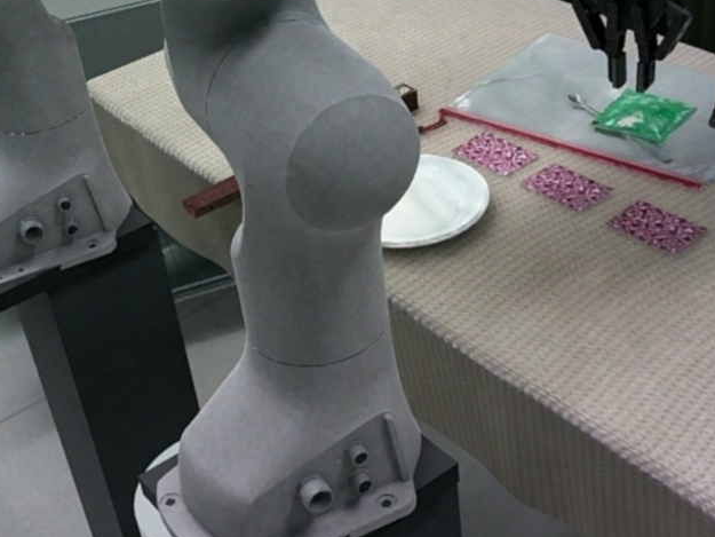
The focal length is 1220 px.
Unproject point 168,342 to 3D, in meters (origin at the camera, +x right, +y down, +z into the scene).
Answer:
(-0.222, 0.087, 1.433)

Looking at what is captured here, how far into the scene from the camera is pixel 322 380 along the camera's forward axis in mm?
899

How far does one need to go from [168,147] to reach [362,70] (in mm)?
786

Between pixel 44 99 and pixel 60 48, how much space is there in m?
0.053

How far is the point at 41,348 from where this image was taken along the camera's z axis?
1.433 meters

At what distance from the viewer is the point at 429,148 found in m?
1.427

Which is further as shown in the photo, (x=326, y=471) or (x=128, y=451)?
(x=128, y=451)

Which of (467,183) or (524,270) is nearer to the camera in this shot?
(524,270)

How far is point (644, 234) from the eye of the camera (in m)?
1.241

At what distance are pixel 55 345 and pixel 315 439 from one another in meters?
0.553

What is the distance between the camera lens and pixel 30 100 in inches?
47.64

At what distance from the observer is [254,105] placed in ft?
2.440

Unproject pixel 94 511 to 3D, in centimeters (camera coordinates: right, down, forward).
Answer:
(-34.4, 31.7, 159.7)

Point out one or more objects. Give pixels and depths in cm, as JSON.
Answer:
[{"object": "green packet", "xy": [656, 125], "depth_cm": 139.2}, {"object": "pink paper square", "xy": [629, 221], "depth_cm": 126.2}, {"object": "pink card", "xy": [558, 182], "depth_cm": 133.5}, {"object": "folding fan", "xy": [203, 206], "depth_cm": 135.3}]

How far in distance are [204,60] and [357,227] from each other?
0.504 feet

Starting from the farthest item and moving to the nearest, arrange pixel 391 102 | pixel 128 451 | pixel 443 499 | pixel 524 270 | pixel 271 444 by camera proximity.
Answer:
pixel 128 451 → pixel 524 270 → pixel 443 499 → pixel 271 444 → pixel 391 102

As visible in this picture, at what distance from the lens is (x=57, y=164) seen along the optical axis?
4.115 ft

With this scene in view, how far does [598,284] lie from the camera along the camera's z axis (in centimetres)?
118.6
